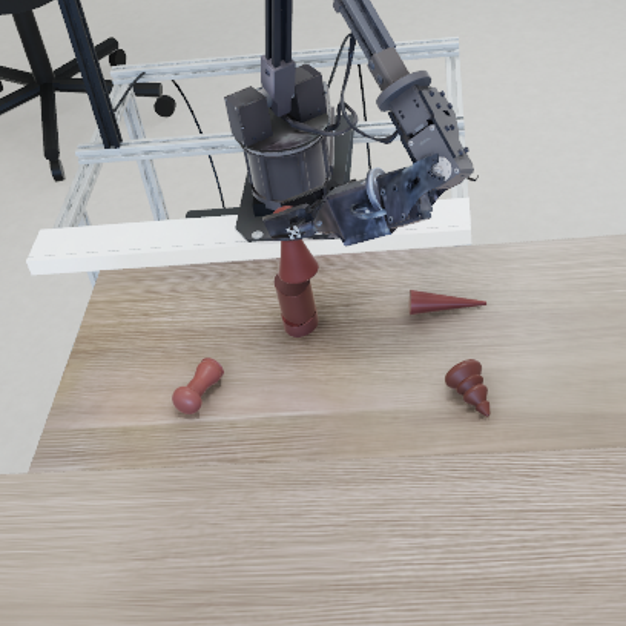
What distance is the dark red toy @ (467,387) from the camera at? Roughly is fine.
90 centimeters or so.
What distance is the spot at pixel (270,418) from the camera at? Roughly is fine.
94 centimeters or so.
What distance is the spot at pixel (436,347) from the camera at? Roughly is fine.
98 centimeters or so.
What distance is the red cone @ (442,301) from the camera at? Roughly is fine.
100 centimeters or so.
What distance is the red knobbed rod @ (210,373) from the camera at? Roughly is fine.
96 centimeters or so.
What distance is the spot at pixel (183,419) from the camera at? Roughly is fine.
95 centimeters or so.
